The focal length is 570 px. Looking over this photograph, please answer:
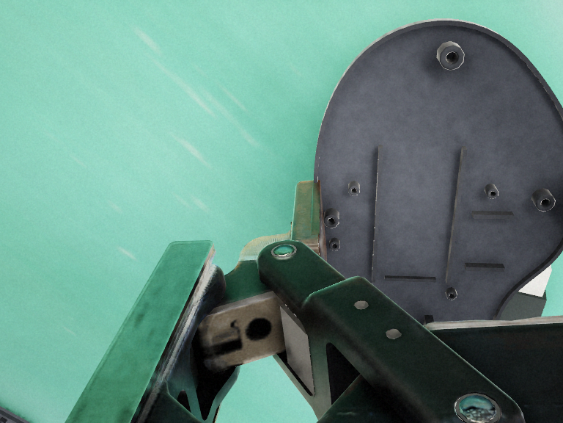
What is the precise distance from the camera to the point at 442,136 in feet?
0.483

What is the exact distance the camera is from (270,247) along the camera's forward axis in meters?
0.122

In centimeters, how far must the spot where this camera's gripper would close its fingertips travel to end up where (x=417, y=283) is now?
2.8

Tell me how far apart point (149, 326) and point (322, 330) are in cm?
2.9

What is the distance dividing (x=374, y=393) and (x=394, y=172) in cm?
8.0

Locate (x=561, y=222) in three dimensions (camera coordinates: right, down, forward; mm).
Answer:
(78, 3, 155)

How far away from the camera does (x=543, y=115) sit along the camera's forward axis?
0.142 m

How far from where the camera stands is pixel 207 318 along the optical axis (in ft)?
0.375

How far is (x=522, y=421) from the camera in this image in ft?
0.229

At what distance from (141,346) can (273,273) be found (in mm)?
31

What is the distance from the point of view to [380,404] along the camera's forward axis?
0.271 feet

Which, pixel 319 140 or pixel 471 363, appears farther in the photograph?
pixel 319 140

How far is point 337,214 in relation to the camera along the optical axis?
15.8 cm

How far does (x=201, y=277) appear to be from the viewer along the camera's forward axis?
0.364 ft

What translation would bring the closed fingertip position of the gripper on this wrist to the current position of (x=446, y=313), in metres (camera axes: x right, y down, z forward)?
(0.004, 0.037, 0.005)

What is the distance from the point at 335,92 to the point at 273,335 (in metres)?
0.062

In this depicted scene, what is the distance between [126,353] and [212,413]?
0.032 meters

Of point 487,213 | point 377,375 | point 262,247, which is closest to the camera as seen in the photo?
point 377,375

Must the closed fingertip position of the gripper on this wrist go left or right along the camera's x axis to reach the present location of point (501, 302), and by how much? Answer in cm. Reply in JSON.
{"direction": "right", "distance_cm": 2.0}

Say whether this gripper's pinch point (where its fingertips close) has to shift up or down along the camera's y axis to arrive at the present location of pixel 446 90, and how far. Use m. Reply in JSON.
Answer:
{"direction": "up", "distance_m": 0.024}

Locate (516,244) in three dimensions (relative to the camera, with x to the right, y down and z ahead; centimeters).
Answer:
(6.7, 0.9, 15.9)

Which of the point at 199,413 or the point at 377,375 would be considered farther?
the point at 199,413

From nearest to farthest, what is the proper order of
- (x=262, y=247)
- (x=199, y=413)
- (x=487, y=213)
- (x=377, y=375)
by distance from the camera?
(x=377, y=375)
(x=199, y=413)
(x=262, y=247)
(x=487, y=213)

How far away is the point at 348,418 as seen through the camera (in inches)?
3.19

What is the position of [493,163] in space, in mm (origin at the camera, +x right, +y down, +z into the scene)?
(56, -13, 149)
